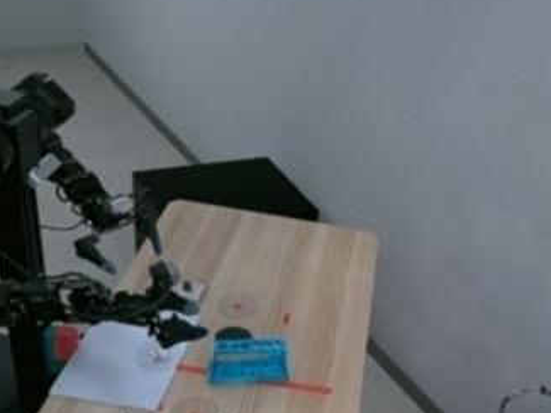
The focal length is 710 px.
Estimate the distance that separates the blue test tube rack at (258, 371) and the white paper sheet at (111, 352). [m] Use a full sentence.
A straight line from the blue test tube rack at (258, 371) to the white paper sheet at (111, 352) would be 0.31 meters long.
Which has more distance from the camera: the blue test tube rack at (258, 371) or point (550, 132)? Use a full sentence.
Measured from the camera, the farther of point (550, 132) and the blue test tube rack at (258, 371) is point (550, 132).
The clear petri dish at (189, 410) closer than 3 meters to the lens?
yes
the white paper sheet at (111, 352) or point (477, 180) nearer to camera
Use a full sentence.
Of the white paper sheet at (111, 352) and point (477, 180), the camera is closer to the white paper sheet at (111, 352).
Next, the distance between point (550, 132) and the clear petri dish at (189, 410). [m] Use a full sentence.
The Euclidean distance from point (550, 132) to the clear petri dish at (189, 410) measures 1.10 meters.
Estimate the distance between the camera and point (199, 214). [m] Use a full sentence.
In this image, the depth of point (199, 214) is roughly 2.05 meters.
